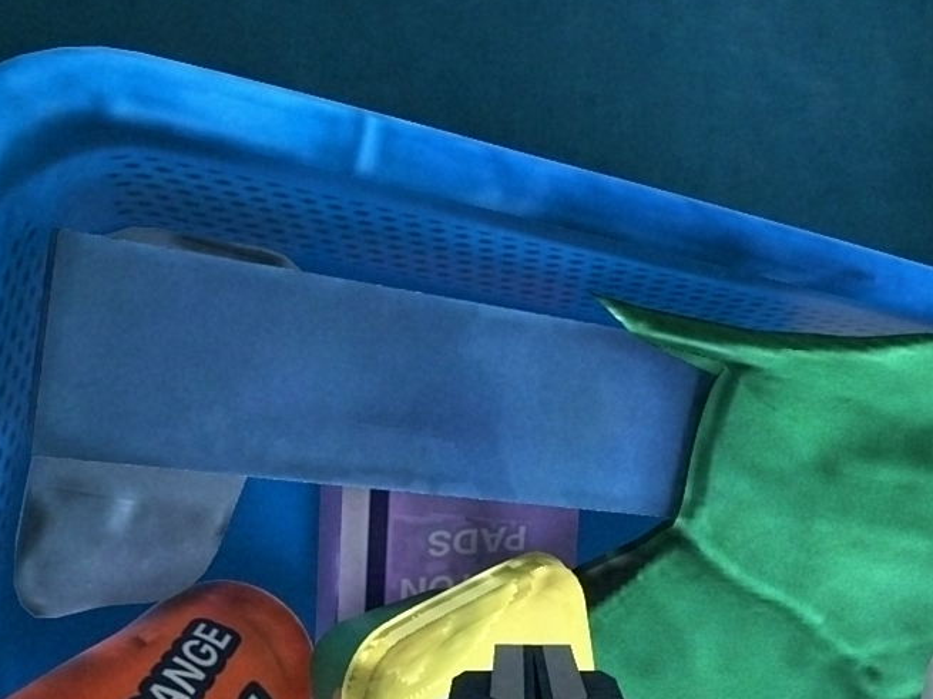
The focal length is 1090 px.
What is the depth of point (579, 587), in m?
0.29
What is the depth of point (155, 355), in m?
0.25
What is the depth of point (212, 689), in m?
0.26
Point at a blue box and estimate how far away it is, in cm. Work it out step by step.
Position in the image: (396, 370)
Edges: (351, 486), (384, 286)
Apparent size = √((384 - 351)² + (486 - 286)²) = 203 px
Physical size ≈ 5.1 cm
Depth = focal length × physical size / apparent size = 1090 × 5.1 / 203 = 27.4 cm
